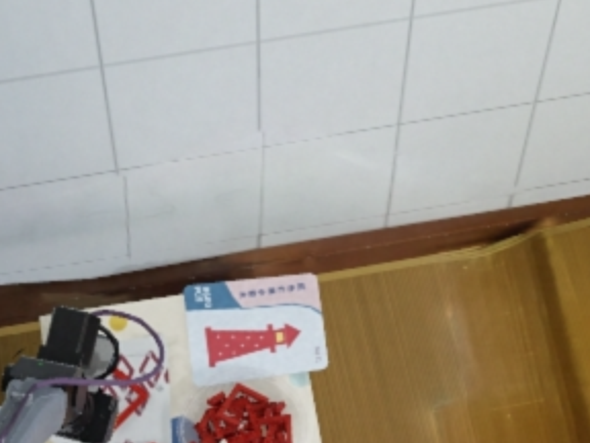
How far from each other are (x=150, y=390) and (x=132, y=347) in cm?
6.9

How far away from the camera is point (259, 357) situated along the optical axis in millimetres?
2439

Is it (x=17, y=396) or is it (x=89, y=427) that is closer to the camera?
(x=17, y=396)

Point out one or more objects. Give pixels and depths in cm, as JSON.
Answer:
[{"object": "clear plastic container", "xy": [263, 382], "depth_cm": 237.5}]

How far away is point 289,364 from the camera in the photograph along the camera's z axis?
7.988 feet

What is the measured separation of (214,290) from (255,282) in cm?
5.8

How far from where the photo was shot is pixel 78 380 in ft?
6.47

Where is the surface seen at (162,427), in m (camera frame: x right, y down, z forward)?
(-0.175, 0.272, 2.390)

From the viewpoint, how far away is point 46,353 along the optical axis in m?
2.05

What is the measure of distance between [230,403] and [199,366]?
0.09 m

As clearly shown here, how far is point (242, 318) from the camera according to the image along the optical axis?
2.47m

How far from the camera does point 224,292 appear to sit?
248.6 centimetres

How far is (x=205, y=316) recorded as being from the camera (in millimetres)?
2467

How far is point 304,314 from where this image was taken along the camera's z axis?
247.0 centimetres

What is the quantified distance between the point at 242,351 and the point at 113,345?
0.37 meters

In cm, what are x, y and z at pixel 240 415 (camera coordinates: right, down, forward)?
(-7.2, 25.5, 238.2)
